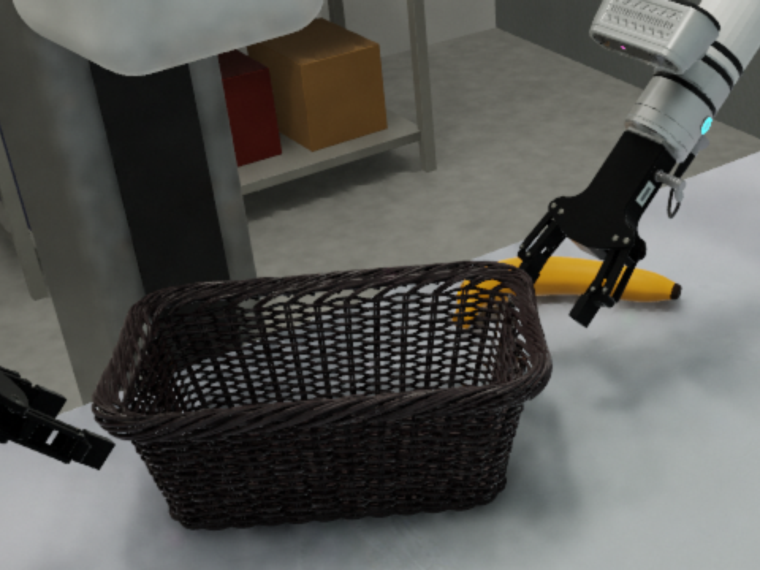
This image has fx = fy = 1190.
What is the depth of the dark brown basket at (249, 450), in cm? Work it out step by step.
Physical span ≈ 28.3 cm
Opposite edges: (95, 415), (549, 379)
Span in the image = √((549 - 95)² + (415 - 379)²) = 455 px
Depth = focal length · physical span / span in the image = 1190 · 28.3 / 455 = 74.0 cm
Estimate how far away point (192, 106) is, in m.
1.118
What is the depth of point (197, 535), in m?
0.806
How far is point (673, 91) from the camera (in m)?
0.896
